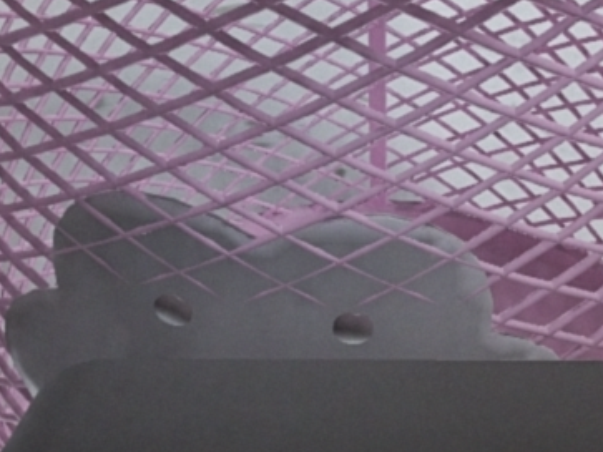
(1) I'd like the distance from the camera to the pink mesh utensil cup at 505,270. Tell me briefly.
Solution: Looks like 9.7 cm.
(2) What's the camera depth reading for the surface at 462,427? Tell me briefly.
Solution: 5.3 cm, roughly.
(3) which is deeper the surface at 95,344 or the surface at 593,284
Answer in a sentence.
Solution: It would be the surface at 593,284.
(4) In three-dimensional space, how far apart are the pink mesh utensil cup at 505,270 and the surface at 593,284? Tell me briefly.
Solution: 9.1 cm
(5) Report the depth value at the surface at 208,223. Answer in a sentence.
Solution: It's 9.6 cm away.
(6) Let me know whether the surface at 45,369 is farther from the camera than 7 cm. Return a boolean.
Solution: true
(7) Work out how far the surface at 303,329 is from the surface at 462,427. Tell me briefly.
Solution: Best guess: 4.7 cm.
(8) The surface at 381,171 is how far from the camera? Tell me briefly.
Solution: Around 9.1 cm.
